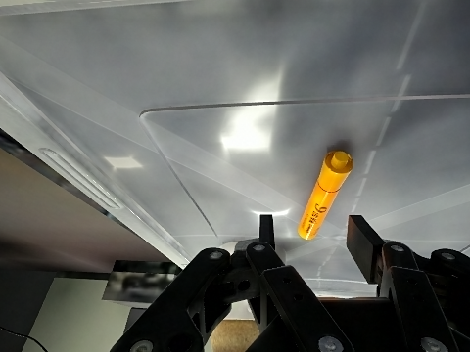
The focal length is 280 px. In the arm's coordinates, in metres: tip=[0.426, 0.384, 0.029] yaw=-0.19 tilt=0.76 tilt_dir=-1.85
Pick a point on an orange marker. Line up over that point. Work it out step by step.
Orange marker: pixel (317, 201)
Where the gripper would land: (307, 162)
Gap right in the image ≈ 0.012 m
Gap up in the image ≈ -0.025 m
Image right, in the arm's axes = (cos(yaw), sin(yaw)) = (cos(-0.19), sin(-0.19)) = (0.982, -0.189)
Image up, in the arm's axes = (-sin(yaw), cos(yaw)) = (0.189, 0.982)
Move = gap right × image right + gap up × image up = 0.012 × (0.982, -0.189) + (-0.025) × (0.189, 0.982) = (0.007, -0.027) m
Goal = tip + move = (0.426, 0.384) + (0.007, -0.027) = (0.433, 0.357) m
Length of the move = √(0.007² + (-0.027)²) = 0.028 m
Lined up before moving (within 0.02 m)? 0.028 ≥ 0.02, so no
